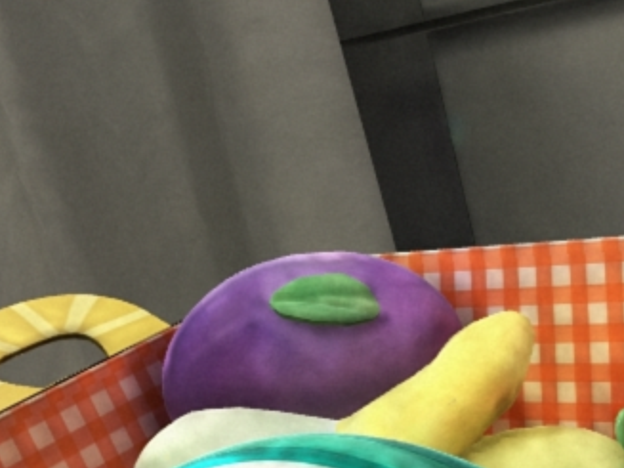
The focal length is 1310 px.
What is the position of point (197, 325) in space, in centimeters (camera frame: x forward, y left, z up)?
(33.7, 2.9, -2.3)

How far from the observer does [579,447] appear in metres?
0.29

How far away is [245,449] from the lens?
0.799 ft

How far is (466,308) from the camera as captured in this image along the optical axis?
371 mm

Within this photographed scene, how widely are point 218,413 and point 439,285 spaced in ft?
0.31

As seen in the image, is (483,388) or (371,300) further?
(371,300)

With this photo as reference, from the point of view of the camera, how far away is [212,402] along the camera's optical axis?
0.33 meters

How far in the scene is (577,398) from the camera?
0.35m

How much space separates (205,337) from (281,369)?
0.072 ft

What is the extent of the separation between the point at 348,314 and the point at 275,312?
0.059 feet

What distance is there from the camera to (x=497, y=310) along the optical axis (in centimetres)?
36.4

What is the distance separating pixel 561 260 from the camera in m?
0.35

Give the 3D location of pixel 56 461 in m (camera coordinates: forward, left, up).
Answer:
(0.328, 0.062, -0.056)

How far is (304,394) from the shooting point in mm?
326

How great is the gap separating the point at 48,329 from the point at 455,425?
12.5 centimetres

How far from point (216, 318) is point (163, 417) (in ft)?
0.13

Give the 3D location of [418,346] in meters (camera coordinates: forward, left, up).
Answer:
(0.338, -0.028, -0.029)

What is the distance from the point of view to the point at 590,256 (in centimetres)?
34.4

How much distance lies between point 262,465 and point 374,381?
10.0cm

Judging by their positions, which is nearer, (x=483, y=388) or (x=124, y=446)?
(x=483, y=388)
